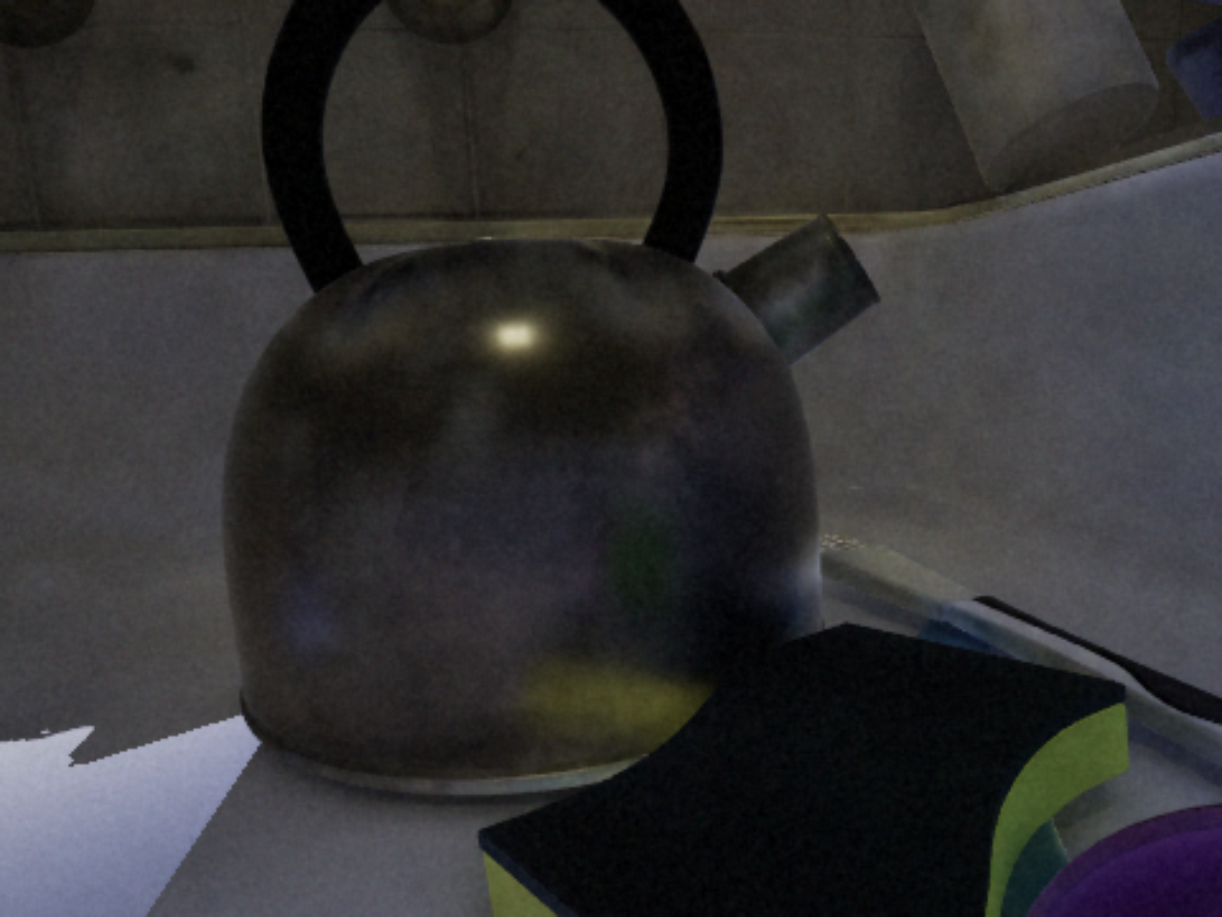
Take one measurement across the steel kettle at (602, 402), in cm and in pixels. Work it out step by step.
Actual size ≈ 14.5 cm
Opposite edges: (254, 366), (806, 424)
Apparent size = √((806 - 254)² + (424 - 366)²) = 555 px
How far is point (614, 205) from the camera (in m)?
0.41
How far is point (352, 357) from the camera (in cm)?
16.7
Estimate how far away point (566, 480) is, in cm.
15.8
